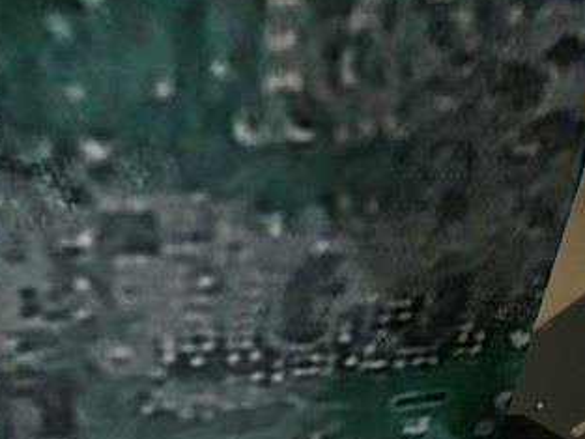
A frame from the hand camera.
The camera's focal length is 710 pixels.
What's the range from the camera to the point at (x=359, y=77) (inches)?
2.7
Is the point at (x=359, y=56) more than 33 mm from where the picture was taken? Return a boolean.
true
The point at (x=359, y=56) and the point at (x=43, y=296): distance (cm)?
3.9
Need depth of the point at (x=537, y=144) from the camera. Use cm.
8.0
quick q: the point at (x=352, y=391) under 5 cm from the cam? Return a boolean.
false
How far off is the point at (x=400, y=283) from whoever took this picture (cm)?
8.4
